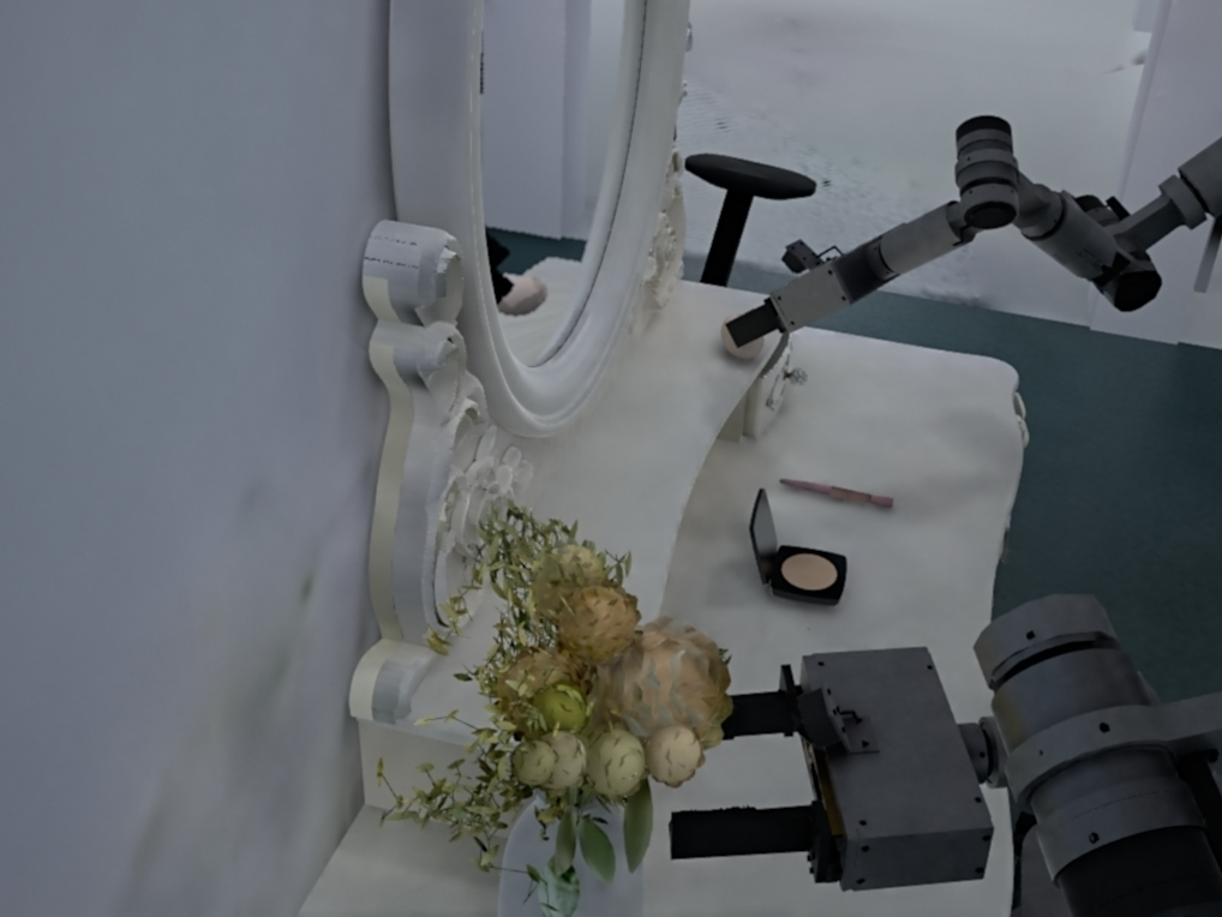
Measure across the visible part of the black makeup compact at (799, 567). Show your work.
Physical size ~ 11.1 cm
Edge pixels: (749, 526), (840, 601)
Size in pixels = sqrt((840 - 749)**2 + (601 - 526)**2) = 118 px
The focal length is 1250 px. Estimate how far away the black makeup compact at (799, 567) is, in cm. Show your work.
Distance from the camera = focal length * physical size / size in pixels = 1250 * 11.1 / 118 = 117.6 cm
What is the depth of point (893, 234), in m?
1.16
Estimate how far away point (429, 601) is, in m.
0.84
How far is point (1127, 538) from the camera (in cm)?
254.8
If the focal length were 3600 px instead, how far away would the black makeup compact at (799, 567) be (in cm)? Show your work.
Distance from the camera = focal length * physical size / size in pixels = 3600 * 11.1 / 118 = 338.6 cm
